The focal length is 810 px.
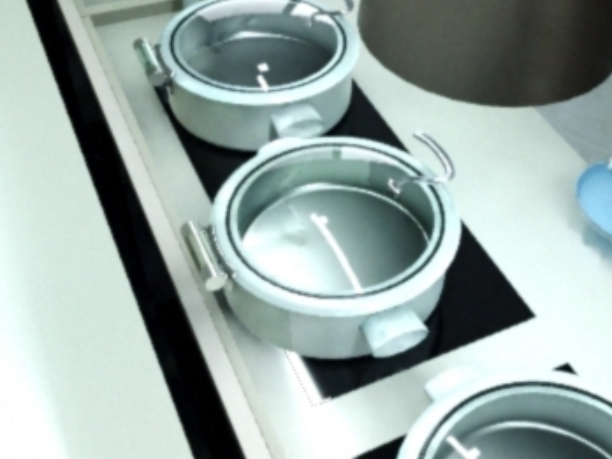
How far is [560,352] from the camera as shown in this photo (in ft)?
3.570

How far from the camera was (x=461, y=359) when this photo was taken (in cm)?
108.5

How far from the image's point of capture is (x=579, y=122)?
286.6 cm

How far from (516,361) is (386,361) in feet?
0.583

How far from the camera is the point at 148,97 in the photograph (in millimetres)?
1488

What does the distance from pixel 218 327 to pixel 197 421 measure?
1025mm

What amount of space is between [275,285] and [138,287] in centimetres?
141.7

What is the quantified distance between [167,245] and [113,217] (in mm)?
1410

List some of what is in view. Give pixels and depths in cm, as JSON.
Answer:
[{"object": "large white pot", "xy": [218, 62], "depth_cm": 133.3}, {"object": "wide white pot", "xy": [278, 238], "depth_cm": 106.0}]

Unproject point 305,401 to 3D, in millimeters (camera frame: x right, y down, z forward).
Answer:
(0, 220, 1047)

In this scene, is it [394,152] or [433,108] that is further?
[433,108]

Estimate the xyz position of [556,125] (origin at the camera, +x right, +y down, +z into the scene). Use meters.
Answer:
(0.904, -0.375, 2.853)

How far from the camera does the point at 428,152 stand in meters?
1.380

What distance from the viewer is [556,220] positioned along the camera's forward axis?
4.141 ft

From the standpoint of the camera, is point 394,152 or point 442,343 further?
point 394,152

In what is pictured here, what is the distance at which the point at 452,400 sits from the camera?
0.903m

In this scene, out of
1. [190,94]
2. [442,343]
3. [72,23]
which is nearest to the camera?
[442,343]

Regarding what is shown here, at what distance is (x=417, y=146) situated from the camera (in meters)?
1.389
